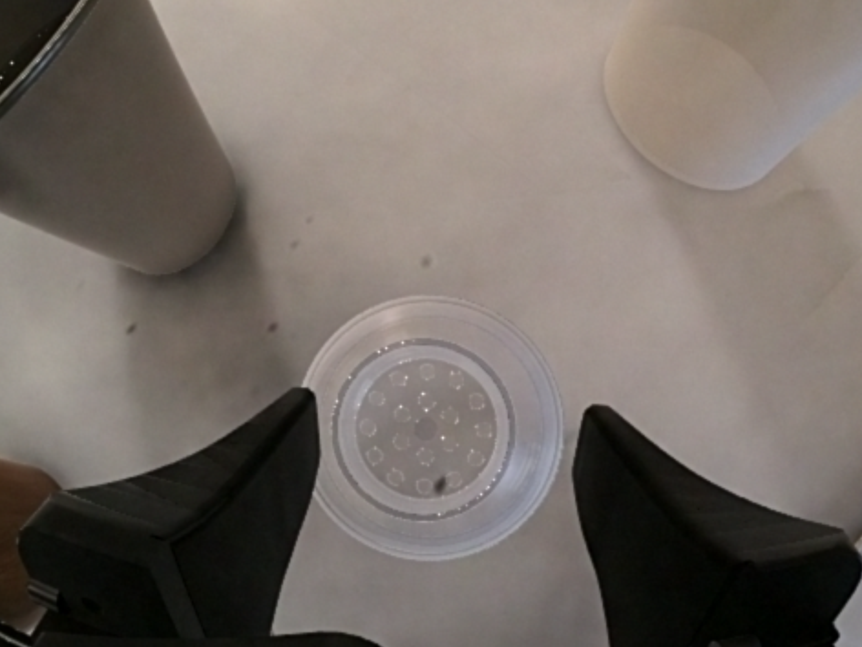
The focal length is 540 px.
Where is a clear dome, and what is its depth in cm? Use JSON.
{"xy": [499, 509], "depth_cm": 12.7}
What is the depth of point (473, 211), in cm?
20.1
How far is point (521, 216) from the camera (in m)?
0.201
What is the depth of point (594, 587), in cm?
16.5
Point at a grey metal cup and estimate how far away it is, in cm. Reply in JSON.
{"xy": [84, 147], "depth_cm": 10.2}
